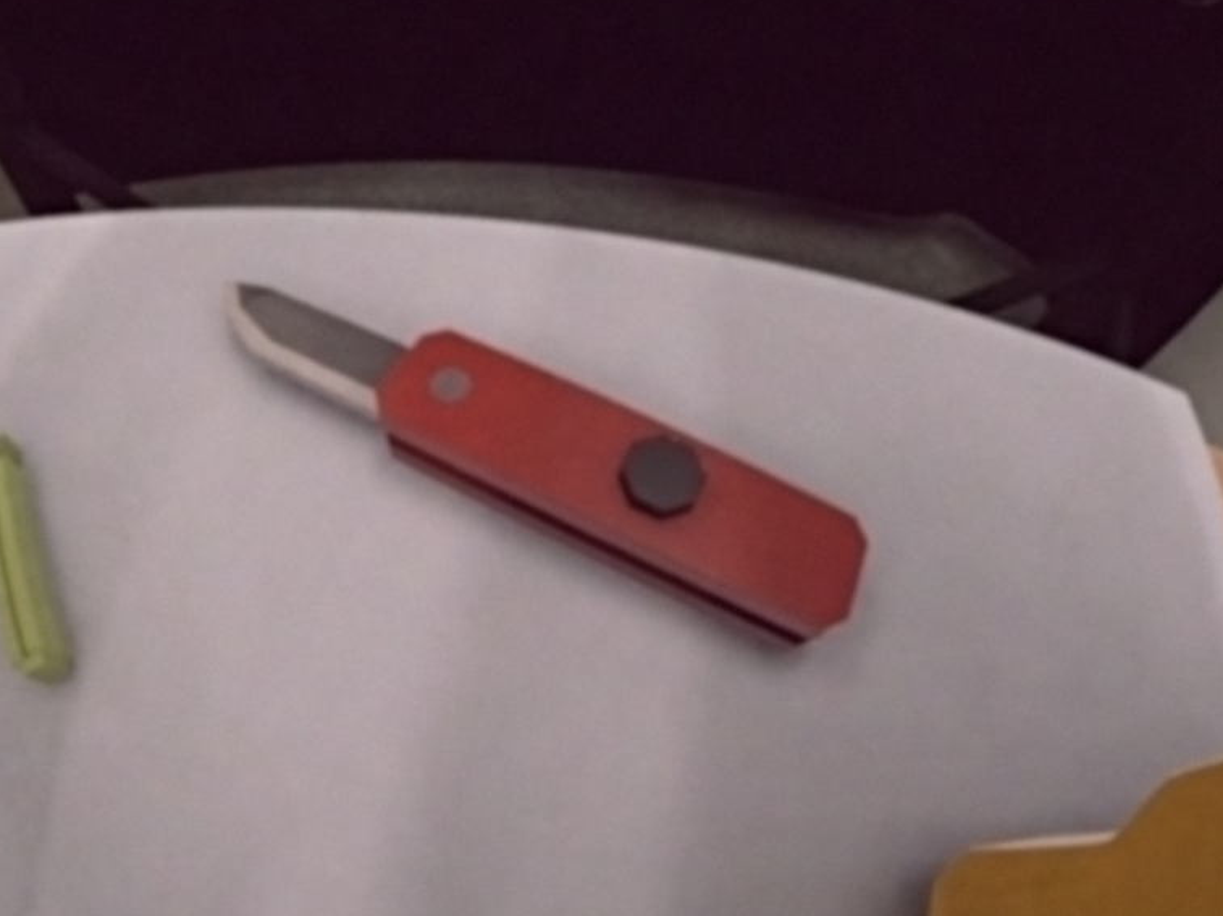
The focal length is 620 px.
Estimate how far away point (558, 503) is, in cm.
10.2
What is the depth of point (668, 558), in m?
0.098
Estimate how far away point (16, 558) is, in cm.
9.6
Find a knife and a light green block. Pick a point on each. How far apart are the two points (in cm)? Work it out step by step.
Knife: at (672, 527), depth ≈ 10.0 cm
Light green block: at (47, 664), depth ≈ 8.9 cm
Gap across the image ≈ 11.9 cm
Depth gap = 10.0 - 8.9 = 1.1 cm
Total distance = √(gap across the image² + depth gap²) = √(11.9² + 1.1²) = 12.0 cm
